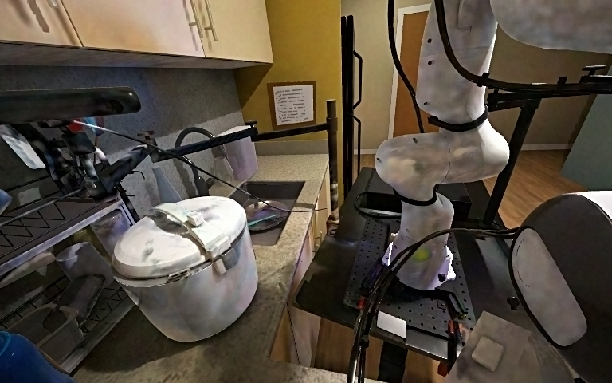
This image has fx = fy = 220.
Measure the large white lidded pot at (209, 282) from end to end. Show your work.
Physical span ≈ 29.9 cm
Edges: (169, 202), (200, 339)
Span in the image = √((200 − 169)² + (339 − 202)²) = 140 px
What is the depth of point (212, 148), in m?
1.239
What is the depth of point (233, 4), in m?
0.912
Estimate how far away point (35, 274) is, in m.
0.559
